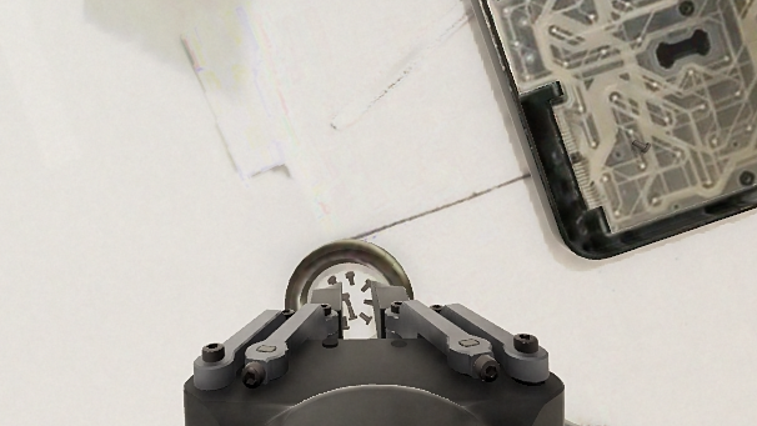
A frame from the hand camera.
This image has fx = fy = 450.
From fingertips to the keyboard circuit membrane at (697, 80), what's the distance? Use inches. 8.1
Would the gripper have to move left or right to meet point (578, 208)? right
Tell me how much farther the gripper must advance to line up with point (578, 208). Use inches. 0.9
